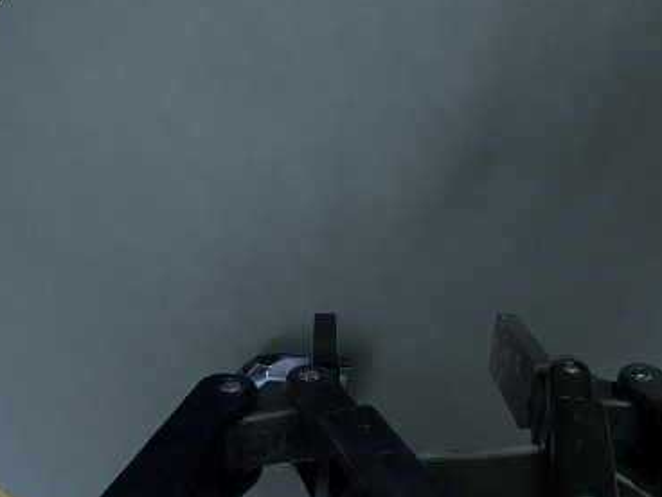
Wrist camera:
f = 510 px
Depth of the spot at pixel [258, 117] from the viewer? In centimeters, please. Round it. Format: JSON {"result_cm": 24}
Depth of the spot at pixel [655, 144] from the viewer? In centimeters, please. Round it. Format: JSON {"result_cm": 25}
Depth of the spot at pixel [9, 397] from the viewer? In centimeters, please. Round it. Format: JSON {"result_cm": 28}
